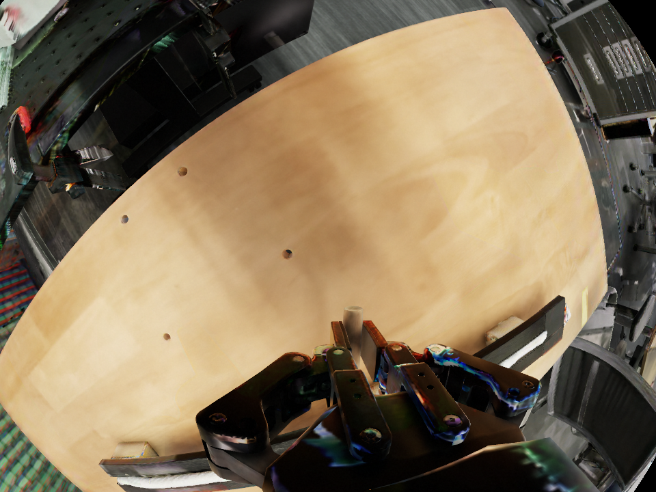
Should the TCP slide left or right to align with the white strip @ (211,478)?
left
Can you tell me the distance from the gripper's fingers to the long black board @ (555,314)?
315 mm
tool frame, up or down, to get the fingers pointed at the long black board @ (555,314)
down
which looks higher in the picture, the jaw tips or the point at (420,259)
the point at (420,259)
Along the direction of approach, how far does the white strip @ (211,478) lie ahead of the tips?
29 mm
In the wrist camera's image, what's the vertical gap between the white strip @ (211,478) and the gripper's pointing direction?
down: 199 mm
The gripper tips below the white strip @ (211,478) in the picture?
no
